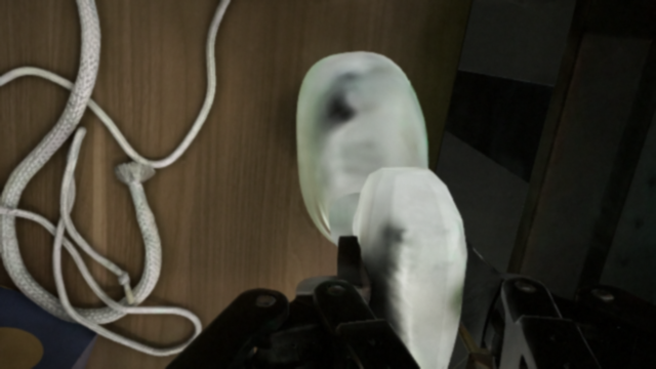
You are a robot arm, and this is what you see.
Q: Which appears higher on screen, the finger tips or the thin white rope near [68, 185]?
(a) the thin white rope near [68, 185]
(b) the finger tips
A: a
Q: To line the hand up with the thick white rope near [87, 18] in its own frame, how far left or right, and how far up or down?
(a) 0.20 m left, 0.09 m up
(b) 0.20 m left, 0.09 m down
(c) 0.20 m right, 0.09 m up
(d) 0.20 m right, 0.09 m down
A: a
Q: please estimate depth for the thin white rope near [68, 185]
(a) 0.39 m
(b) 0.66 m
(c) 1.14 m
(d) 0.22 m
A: a
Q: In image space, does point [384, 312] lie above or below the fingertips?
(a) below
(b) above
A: a
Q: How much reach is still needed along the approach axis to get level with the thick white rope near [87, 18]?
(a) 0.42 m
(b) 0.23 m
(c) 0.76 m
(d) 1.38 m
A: b
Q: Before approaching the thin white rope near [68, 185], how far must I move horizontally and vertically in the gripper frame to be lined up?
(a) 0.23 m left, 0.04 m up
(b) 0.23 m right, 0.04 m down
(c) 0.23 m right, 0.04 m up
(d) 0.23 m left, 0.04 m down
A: d
